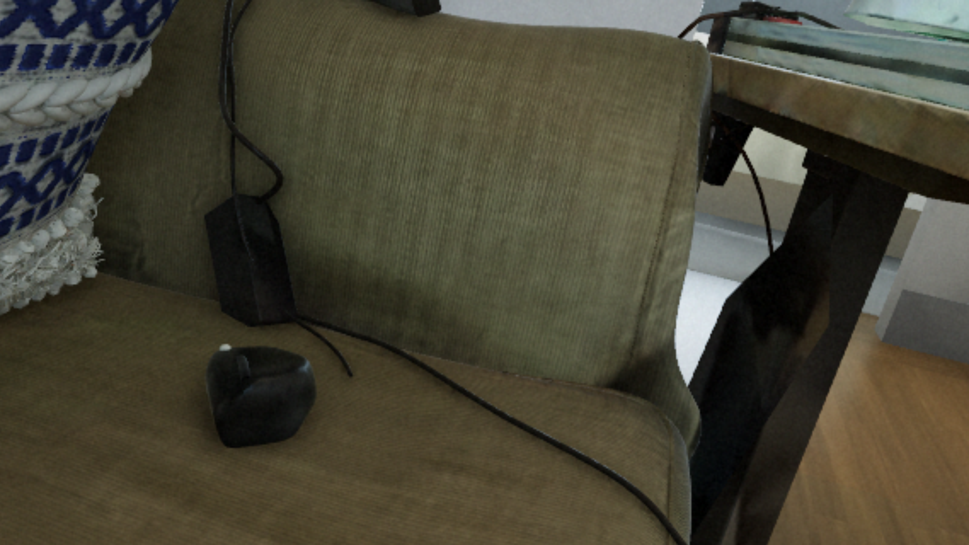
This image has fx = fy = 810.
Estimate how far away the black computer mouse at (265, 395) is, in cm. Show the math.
Real size ≈ 6.8 cm
Endpoints: (207, 395), (316, 395)
Size in pixels = 316 - 207 = 109 px
Distance from the camera = focal length · real size / size in pixels = 810 · 6.8 / 109 = 50.5 cm
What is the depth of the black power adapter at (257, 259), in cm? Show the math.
Real size ≈ 6.3 cm
Endpoints: (214, 269), (285, 254)
Size in pixels = √((285 - 214)² + (269 - 254)²) = 73 px
Distance from the camera = focal length · real size / size in pixels = 810 · 6.3 / 73 = 69.9 cm
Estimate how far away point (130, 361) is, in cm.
58.9
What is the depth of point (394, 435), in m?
0.549
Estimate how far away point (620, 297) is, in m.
0.623
